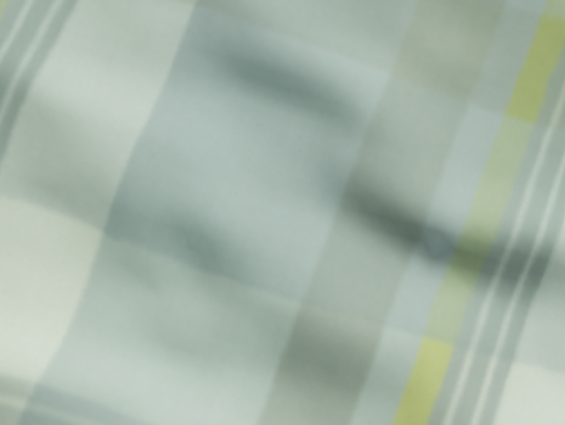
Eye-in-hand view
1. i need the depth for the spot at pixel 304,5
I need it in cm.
20.7 centimeters
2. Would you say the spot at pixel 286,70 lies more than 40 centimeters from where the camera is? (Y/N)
N
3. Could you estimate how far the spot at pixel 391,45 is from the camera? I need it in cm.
20.7 centimeters
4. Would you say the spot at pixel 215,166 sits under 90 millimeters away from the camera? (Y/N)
N
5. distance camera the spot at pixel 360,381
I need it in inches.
7.9 inches
